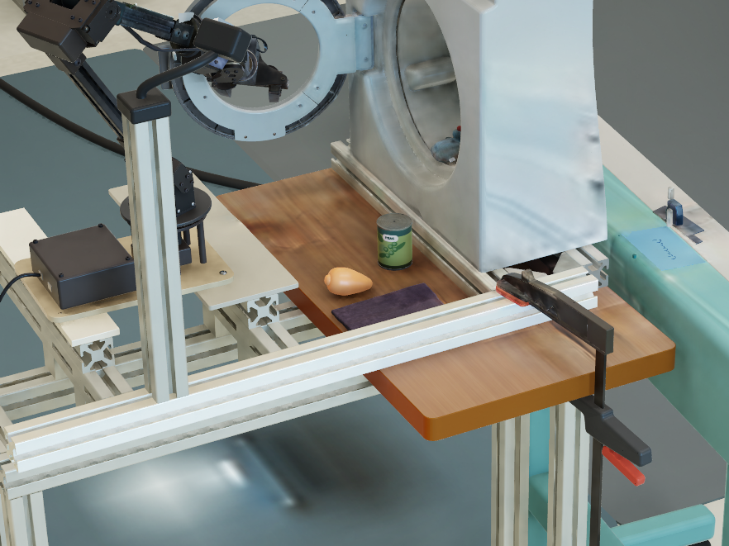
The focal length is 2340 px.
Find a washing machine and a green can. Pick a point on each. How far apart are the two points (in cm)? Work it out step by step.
Washing machine: at (536, 115), depth ≈ 268.7 cm
Green can: at (388, 256), depth ≈ 283.6 cm
Difference in the image plane ≈ 23.5 cm
Depth difference = 283.6 - 268.7 = 14.9 cm
Total distance = √(difference in the image plane² + depth difference²) = √(23.5² + 14.9²) = 27.8 cm
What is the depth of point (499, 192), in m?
2.714
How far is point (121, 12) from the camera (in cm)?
248.1
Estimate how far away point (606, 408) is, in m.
2.639
